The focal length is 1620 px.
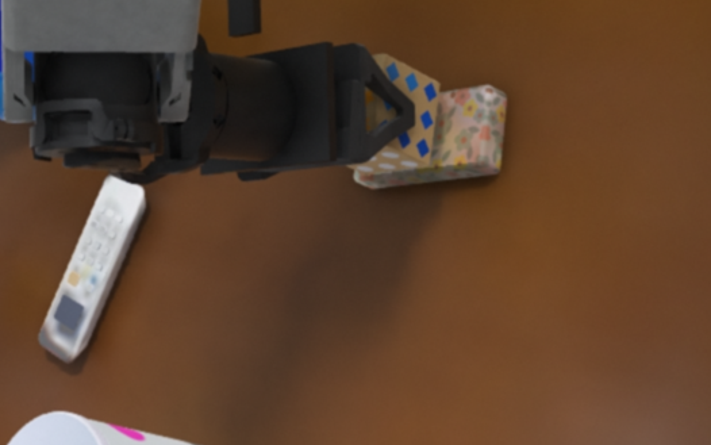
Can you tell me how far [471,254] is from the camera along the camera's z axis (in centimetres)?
100.1

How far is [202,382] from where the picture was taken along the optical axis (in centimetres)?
112.9

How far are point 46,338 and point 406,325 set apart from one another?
1.107 ft

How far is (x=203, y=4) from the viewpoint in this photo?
123.6 cm

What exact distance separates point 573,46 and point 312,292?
0.795ft

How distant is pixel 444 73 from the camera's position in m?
1.055

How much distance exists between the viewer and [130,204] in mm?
1203

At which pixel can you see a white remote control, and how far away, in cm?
(97,276), 120.6 cm

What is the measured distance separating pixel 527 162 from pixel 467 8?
0.127m

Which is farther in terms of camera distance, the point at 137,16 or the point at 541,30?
the point at 541,30

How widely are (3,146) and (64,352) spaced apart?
0.233 metres

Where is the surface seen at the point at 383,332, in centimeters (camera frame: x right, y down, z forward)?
(1.8, 7.0, 103.2)

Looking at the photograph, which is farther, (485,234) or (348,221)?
(348,221)

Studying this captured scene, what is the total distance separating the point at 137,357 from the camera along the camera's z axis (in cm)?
118.0

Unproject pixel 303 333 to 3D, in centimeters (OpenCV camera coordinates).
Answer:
(-3.5, 7.4, 107.7)

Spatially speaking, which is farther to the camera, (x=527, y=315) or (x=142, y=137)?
(x=527, y=315)

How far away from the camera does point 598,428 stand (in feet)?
2.980

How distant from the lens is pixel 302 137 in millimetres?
895
